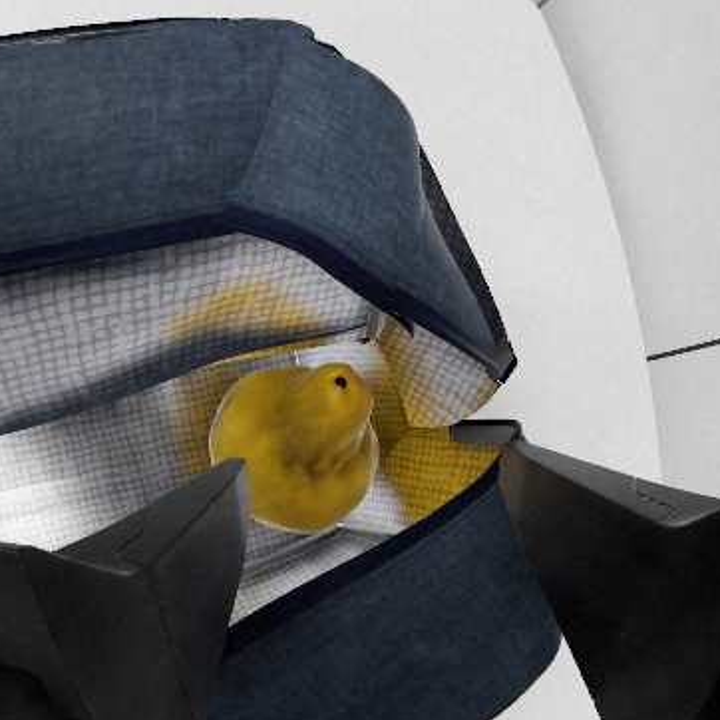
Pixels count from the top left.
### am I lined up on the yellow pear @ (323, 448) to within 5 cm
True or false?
true

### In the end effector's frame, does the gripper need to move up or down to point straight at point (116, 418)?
down

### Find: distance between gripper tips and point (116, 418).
15.8 cm

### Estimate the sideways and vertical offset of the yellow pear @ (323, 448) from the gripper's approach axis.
left 1.1 cm and down 2.6 cm

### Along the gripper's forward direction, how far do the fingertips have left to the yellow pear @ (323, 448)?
6.8 cm

